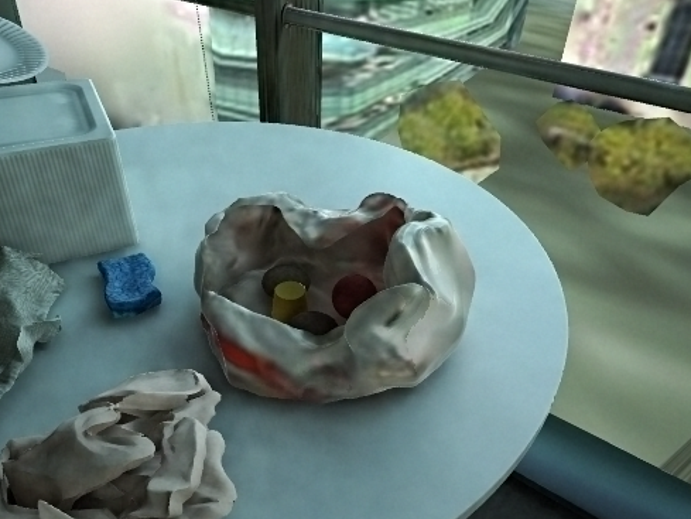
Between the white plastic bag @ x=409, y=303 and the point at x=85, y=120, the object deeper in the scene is the point at x=85, y=120.
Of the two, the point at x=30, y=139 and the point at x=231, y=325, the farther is the point at x=30, y=139.
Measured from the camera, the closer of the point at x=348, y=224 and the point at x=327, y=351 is the point at x=327, y=351.
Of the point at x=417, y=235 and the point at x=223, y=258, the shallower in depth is the point at x=417, y=235.
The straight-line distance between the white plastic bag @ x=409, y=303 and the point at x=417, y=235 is 8.3 cm.
